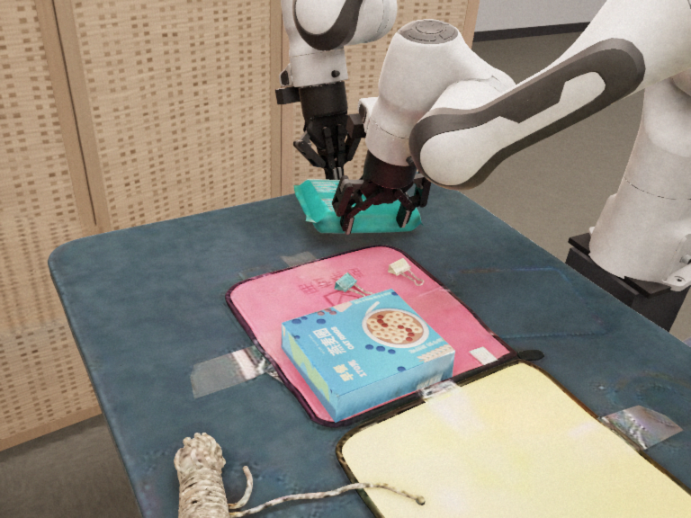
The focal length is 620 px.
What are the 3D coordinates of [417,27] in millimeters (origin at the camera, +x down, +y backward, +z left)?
(-274, -737, -84)

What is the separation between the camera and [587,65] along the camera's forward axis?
0.59 meters

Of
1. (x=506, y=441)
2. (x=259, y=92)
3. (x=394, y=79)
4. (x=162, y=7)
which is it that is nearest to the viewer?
(x=506, y=441)

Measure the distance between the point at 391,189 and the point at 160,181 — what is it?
0.66 m

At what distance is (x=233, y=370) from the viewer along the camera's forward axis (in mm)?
752

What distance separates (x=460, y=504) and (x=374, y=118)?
0.47 meters

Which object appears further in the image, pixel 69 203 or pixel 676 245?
pixel 69 203

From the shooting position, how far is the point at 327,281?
909mm

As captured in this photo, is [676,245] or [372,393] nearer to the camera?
[372,393]

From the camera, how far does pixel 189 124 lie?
1360mm

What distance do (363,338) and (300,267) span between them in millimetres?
222

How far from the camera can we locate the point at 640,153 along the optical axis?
91.3 cm

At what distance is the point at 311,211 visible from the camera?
0.97m

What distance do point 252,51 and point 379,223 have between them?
63.0cm

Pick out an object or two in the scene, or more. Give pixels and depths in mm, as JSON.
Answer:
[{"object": "pink cloth", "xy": [297, 297], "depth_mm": 874}, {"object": "clear tape", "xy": [206, 375], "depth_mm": 742}, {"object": "blue food box", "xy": [330, 351], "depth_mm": 726}]

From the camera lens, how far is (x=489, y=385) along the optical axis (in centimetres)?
75.7

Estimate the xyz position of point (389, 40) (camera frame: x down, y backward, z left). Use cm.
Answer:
(-53.3, -152.4, -10.7)

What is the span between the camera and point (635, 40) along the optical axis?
58.1cm
